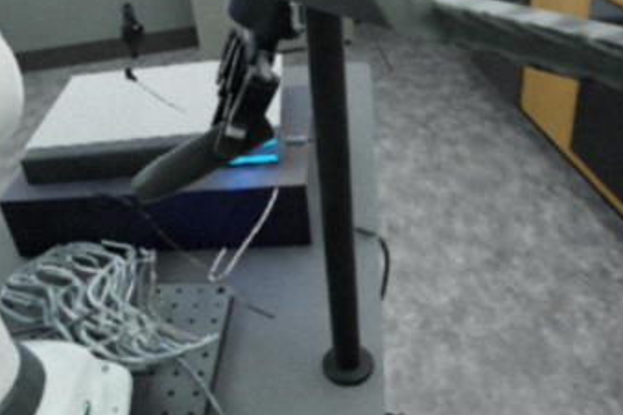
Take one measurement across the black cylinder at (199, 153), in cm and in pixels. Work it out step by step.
Actual span ≈ 3.9 cm
Edge pixels: (191, 138), (210, 173)
Span in the image = √((210 − 191)² + (173 − 138)²) = 40 px
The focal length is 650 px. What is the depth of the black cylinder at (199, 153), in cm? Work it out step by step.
Depth = focal length × actual span ÷ span in the image = 650 × 3.9 ÷ 40 = 63.4 cm
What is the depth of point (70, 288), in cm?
76.9
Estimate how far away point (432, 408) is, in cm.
177.8
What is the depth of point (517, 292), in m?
2.113
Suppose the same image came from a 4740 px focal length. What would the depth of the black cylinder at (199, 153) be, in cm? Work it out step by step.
Depth = focal length × actual span ÷ span in the image = 4740 × 3.9 ÷ 40 = 462.1 cm
